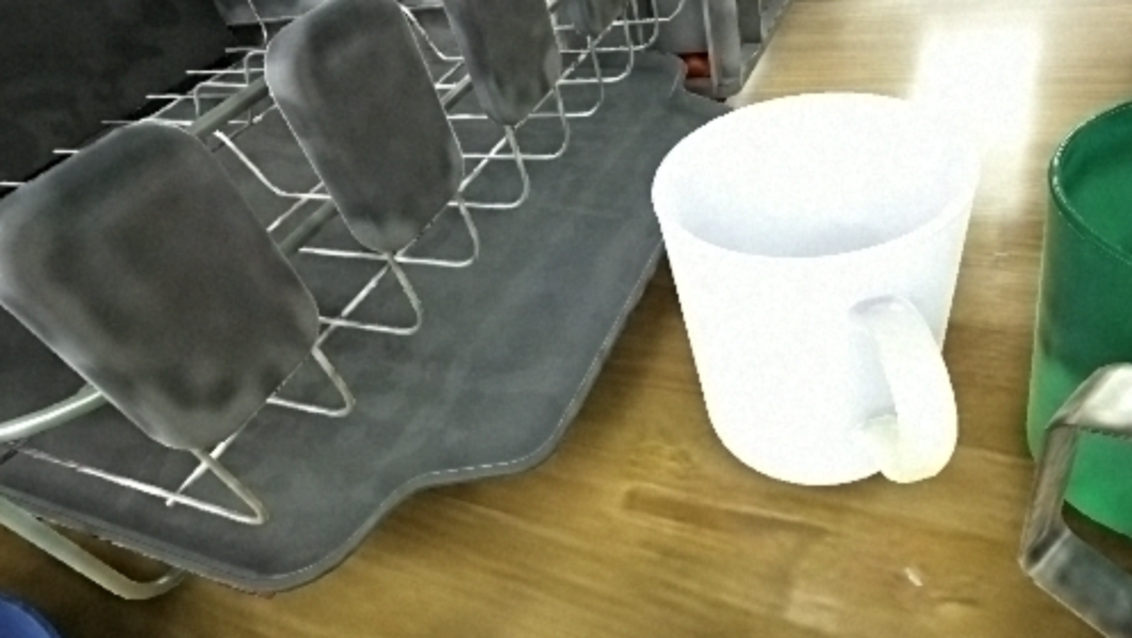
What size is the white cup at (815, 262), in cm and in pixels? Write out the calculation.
Actual span ≈ 10.3 cm
Opposite edges: (815, 93), (815, 484)
Apparent span = 484 − 93 = 391 px
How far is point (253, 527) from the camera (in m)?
0.19
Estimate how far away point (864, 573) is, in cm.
17.8
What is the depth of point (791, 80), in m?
0.38
